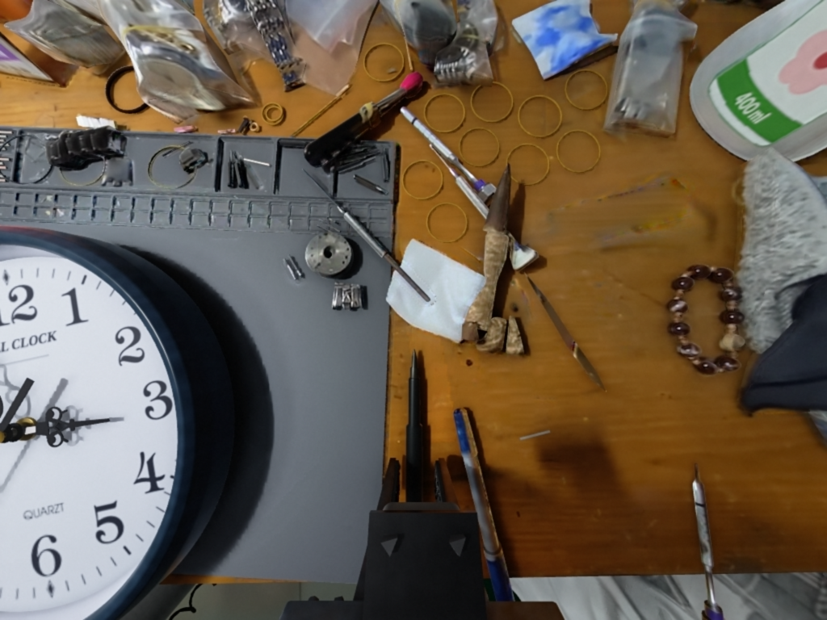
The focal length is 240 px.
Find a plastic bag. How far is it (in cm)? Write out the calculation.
Position in the image: (171, 77)
Edges: (136, 79), (208, 32)
Apparent span = sqrt((208 - 136)^2 + (79 - 32)^2) = 86 px
True span ≈ 5.8 cm
Distance from the camera = focal length * true span / apparent span = 240 * 5.8 / 86 = 16.2 cm
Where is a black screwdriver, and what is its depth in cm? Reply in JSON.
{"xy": [412, 479], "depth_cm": 16.0}
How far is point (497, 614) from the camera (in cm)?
7.0
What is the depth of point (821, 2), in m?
0.13
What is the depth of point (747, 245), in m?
0.17
